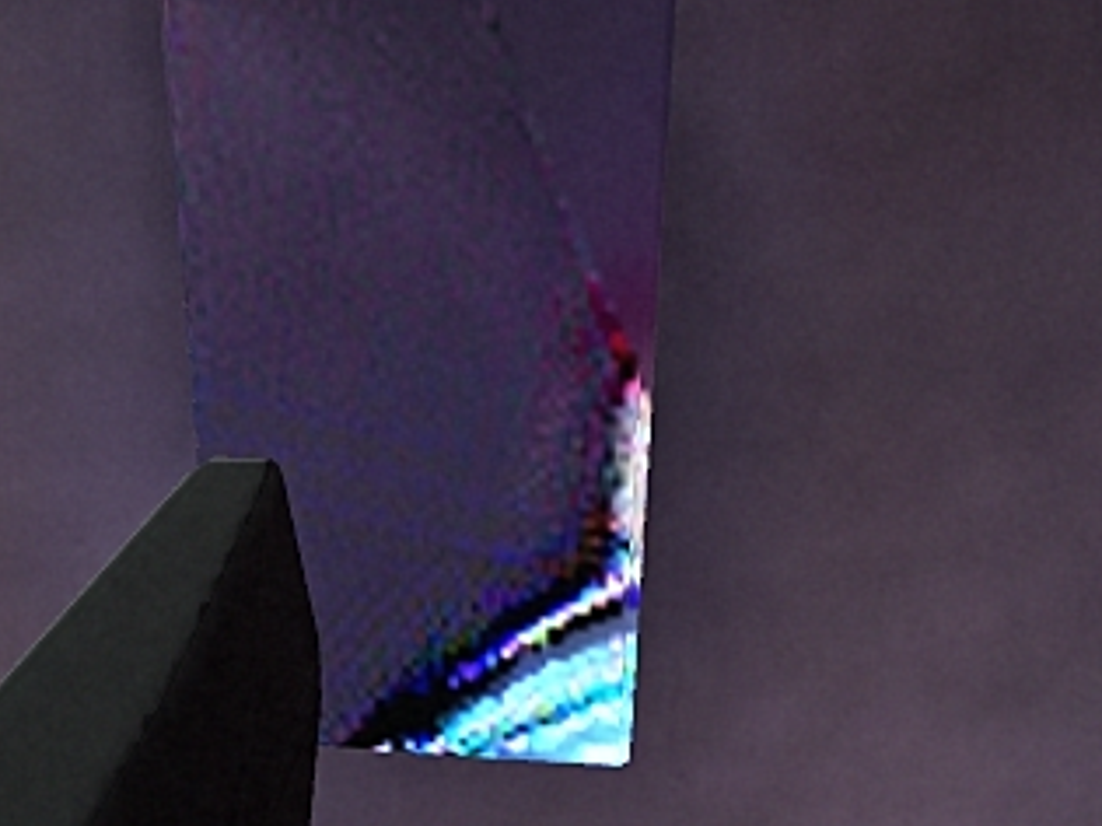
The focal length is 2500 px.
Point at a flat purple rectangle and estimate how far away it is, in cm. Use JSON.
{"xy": [432, 404], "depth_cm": 25.1}
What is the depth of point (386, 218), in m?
0.241
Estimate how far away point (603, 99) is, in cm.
24.2
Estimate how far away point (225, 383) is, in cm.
24.4
